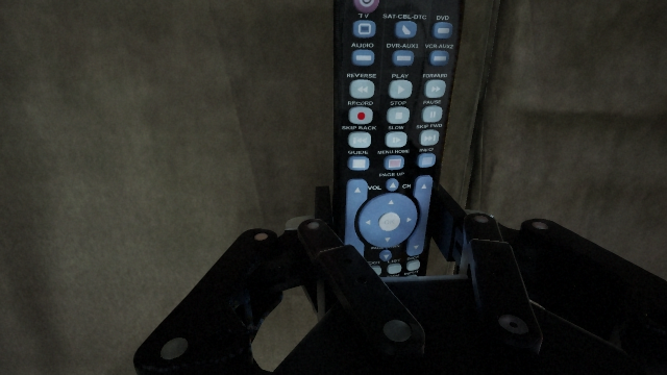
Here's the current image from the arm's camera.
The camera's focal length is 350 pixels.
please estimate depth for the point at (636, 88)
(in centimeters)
It's 19.6 cm away.
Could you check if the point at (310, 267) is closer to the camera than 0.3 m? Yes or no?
yes
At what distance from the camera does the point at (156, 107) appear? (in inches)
The depth is 7.1 in.
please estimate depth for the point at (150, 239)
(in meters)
I'd estimate 0.211 m.
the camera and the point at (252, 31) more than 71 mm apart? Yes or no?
yes
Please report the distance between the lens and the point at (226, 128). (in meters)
About 0.184 m.
